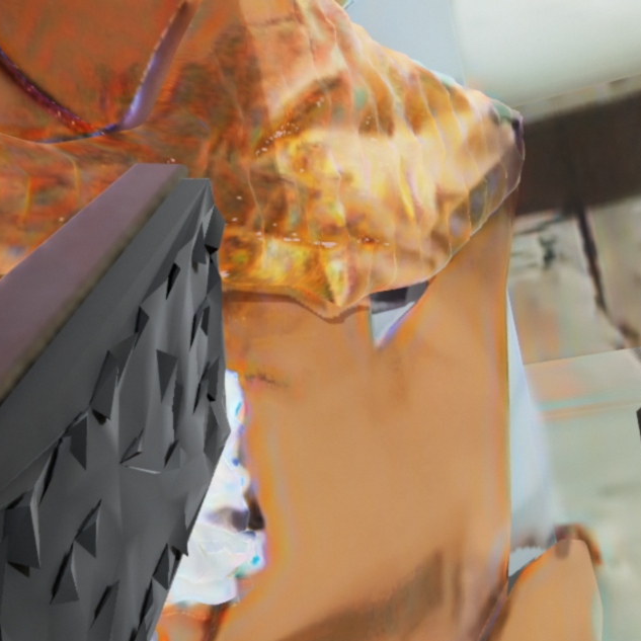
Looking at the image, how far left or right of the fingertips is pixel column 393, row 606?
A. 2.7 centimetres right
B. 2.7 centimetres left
B
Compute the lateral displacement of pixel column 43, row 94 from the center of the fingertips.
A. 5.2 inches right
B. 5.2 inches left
B
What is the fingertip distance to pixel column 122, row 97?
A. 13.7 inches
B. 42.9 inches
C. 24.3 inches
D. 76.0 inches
A
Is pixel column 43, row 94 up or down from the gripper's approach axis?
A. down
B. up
A
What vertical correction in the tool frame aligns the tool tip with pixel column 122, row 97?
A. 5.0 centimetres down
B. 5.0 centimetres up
A
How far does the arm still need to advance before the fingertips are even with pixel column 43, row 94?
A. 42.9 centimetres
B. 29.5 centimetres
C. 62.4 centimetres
B
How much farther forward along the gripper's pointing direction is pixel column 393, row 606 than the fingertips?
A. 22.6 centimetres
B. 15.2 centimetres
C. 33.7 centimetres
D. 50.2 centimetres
C
